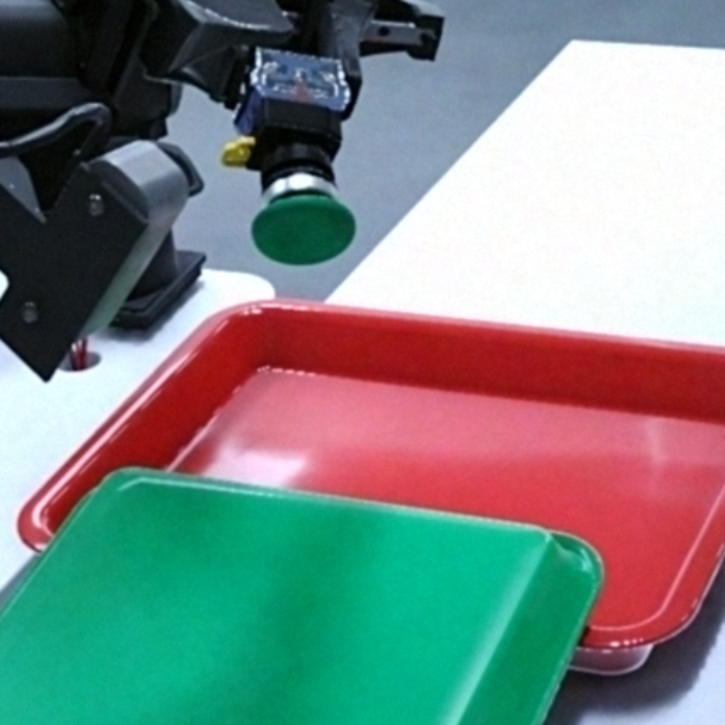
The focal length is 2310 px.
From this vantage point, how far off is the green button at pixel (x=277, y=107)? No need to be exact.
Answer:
33 inches
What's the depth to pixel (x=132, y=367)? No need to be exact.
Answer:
49 inches
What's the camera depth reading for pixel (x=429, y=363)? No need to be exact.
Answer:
47 inches
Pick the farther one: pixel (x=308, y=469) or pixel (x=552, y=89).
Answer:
pixel (x=552, y=89)
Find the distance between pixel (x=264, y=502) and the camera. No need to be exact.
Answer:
39 inches
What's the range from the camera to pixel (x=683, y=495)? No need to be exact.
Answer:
42 inches
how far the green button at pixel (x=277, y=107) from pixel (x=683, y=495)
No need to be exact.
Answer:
13 inches
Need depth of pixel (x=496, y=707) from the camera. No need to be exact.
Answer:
35 inches
